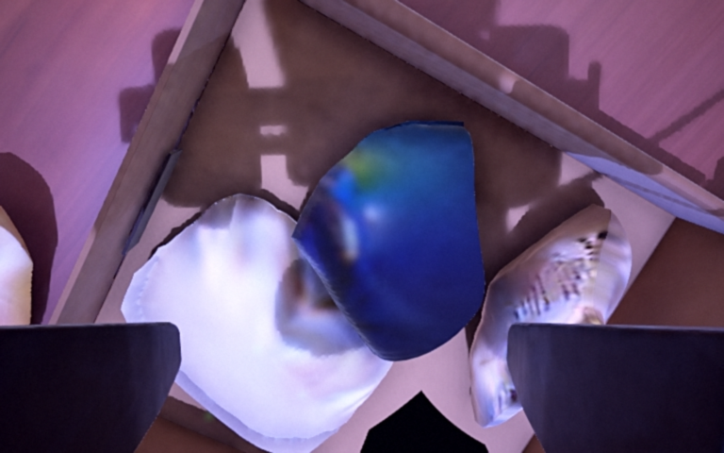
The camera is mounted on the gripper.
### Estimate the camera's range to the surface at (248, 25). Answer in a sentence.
Relative to the camera, the surface at (248, 25) sits at a depth of 8.3 inches.

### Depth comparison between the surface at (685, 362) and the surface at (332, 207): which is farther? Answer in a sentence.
Of the surface at (685, 362) and the surface at (332, 207), the one farther from the camera is the surface at (332, 207).

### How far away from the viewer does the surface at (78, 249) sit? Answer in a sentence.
Looking through the camera, the surface at (78, 249) is about 9.0 inches away.

